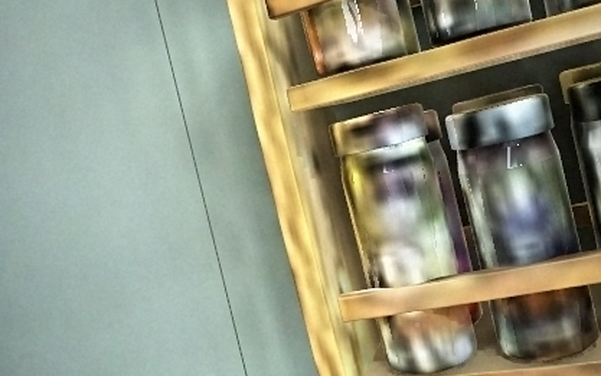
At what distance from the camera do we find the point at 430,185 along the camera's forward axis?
0.901ft

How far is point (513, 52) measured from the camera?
9.56 inches

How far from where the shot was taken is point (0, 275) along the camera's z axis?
0.439 metres

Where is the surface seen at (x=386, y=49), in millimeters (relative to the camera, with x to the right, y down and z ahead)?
(34, -55, 266)

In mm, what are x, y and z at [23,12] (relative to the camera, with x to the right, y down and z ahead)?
(-166, -106, 405)

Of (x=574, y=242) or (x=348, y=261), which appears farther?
(x=348, y=261)

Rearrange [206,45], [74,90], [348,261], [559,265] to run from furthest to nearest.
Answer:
[74,90] → [206,45] → [348,261] → [559,265]

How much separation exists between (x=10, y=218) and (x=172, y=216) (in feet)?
0.368

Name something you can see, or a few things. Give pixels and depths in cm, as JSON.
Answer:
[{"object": "spice jar", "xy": [375, 183], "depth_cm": 27.0}]

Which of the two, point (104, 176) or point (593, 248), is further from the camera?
point (104, 176)

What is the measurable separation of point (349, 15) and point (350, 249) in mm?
131

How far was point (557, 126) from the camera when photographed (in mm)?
335

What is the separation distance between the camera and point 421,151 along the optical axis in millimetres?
274

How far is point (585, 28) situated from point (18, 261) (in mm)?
359

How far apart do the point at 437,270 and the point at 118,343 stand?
0.234 m

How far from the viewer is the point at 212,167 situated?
15.28 inches

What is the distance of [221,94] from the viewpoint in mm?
380

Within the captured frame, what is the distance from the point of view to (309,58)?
1.104 ft
